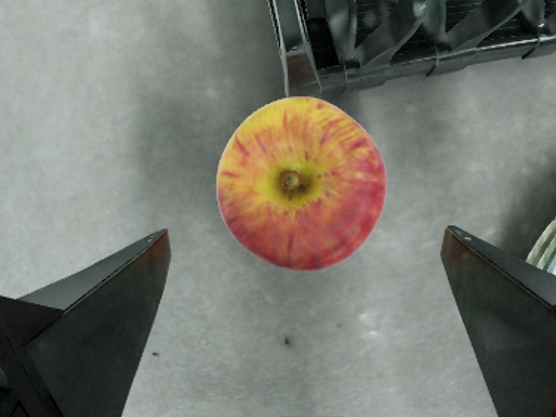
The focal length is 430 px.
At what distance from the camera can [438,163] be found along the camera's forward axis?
0.21m

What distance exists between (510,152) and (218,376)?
198 mm

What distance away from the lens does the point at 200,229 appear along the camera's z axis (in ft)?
0.71

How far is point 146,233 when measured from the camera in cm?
21.9

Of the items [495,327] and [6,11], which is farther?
[6,11]

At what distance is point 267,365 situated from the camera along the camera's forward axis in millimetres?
215

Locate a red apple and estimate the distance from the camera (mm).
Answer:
[328, 187], 152 mm

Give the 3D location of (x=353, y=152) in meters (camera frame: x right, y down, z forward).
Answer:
(0.027, -0.020, 0.149)

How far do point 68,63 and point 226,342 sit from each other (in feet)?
0.59

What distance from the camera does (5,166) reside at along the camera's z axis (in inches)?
8.89

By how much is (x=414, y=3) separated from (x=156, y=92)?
142mm

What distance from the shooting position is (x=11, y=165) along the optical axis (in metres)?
0.23

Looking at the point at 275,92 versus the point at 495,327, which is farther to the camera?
the point at 275,92

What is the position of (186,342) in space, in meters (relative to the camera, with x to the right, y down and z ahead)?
(-0.049, 0.070, 0.217)

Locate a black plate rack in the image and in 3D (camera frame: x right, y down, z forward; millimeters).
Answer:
[369, 9], at (47, -103, 204)

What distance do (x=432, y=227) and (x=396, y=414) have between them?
0.10 metres

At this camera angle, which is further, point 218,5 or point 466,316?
point 218,5

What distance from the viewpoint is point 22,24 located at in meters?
0.23

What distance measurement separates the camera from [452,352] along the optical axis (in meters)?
0.21
